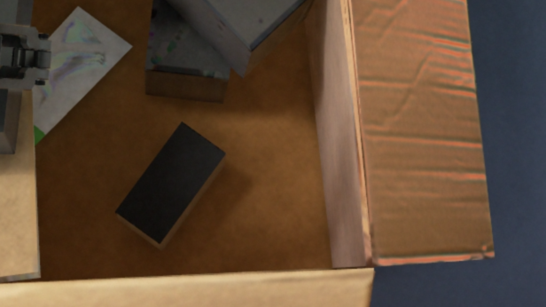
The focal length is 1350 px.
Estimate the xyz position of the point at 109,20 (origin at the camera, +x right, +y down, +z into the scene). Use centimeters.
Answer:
(-14.7, -11.9, 121.6)

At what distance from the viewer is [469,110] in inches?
41.06

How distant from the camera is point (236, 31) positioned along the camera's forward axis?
3.372ft

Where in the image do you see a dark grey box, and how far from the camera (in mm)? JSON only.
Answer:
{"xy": [174, 68], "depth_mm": 1108}

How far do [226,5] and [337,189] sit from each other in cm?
17.7

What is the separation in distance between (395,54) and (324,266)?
0.273 m

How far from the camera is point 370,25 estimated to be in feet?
3.176

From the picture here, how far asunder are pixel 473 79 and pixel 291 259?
0.813 feet

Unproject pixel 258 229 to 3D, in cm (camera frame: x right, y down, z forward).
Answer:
(-1.3, 6.7, 119.4)

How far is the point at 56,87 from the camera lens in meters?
1.173

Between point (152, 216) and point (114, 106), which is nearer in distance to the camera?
point (152, 216)

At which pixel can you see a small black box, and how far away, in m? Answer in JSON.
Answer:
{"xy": [169, 180], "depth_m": 1.126}

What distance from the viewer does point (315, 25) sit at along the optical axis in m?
1.142

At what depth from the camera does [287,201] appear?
1.200 meters

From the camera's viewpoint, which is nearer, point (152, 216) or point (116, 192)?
point (152, 216)

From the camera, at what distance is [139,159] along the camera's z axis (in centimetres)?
119.8

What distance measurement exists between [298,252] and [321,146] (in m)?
0.095

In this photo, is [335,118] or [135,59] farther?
[135,59]

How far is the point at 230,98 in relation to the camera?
47.68 inches
